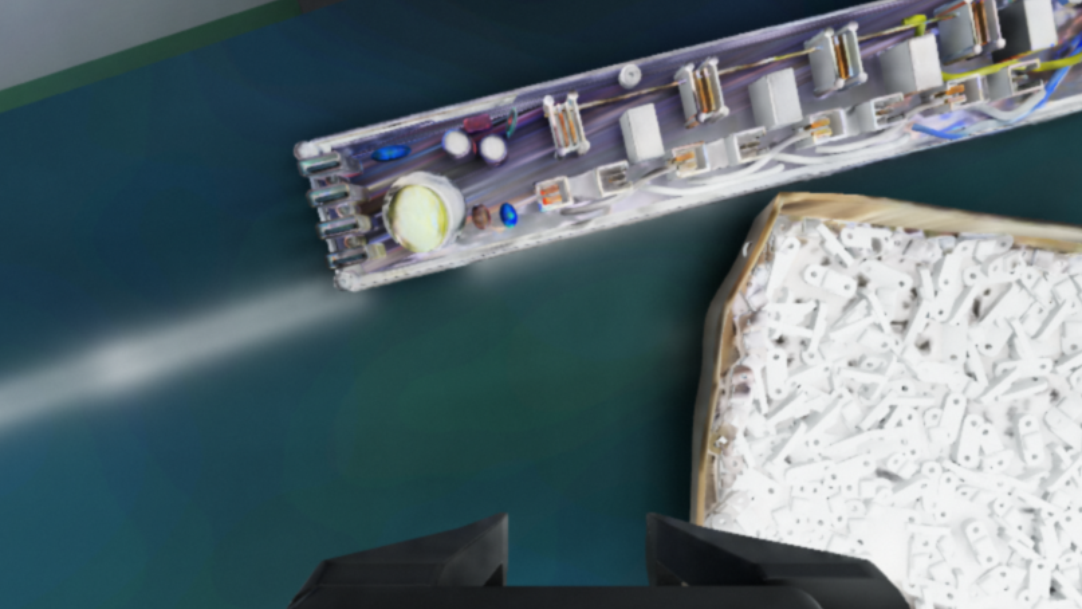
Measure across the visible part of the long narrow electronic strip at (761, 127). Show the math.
Physical span ≈ 6.1 cm
Endpoints: (739, 35), (776, 187)
Apparent span = √((776 - 739)² + (187 - 35)²) = 156 px
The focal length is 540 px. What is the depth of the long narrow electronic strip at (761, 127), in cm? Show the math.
Distance from the camera = focal length · physical span / apparent span = 540 · 6.1 / 156 = 21.1 cm
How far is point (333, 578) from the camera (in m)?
0.073
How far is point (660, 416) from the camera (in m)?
0.236
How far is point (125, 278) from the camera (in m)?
0.224
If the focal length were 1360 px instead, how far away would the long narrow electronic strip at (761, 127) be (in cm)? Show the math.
Distance from the camera = focal length · physical span / apparent span = 1360 · 6.1 / 156 = 53.2 cm
